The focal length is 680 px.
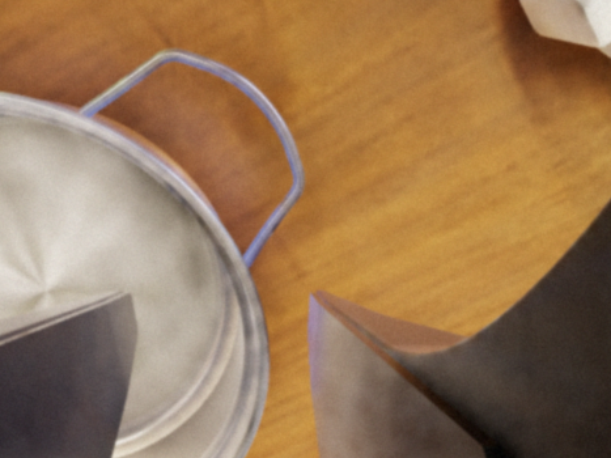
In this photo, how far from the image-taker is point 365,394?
0.07 m

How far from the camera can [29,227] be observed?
0.14 metres

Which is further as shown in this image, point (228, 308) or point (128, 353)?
point (228, 308)

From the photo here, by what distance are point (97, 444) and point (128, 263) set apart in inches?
2.10

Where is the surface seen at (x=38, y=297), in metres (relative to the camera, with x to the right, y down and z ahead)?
(-0.060, 0.015, 0.149)

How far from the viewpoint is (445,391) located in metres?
0.05

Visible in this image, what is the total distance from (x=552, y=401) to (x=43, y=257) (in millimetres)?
134

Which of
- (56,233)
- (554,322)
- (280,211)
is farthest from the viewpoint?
(56,233)

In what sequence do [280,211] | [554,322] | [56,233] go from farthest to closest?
[56,233]
[280,211]
[554,322]

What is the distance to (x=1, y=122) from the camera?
0.14 m

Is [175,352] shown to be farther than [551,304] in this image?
Yes

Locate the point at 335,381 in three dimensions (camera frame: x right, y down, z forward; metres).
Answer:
(0.004, 0.020, 0.090)

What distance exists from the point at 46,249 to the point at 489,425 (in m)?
0.13

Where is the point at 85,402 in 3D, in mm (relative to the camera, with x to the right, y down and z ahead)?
(-31, 24, 94)

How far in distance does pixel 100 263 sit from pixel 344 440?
0.08 m

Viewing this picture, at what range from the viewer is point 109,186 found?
141 mm

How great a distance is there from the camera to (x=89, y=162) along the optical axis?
0.14 meters

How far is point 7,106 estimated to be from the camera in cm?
10.9

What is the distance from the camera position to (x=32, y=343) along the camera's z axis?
73mm

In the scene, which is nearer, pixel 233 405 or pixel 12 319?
pixel 12 319

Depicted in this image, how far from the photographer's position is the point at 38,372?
7.5 cm

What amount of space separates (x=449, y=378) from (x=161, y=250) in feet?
0.36

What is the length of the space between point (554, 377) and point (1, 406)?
0.06 meters
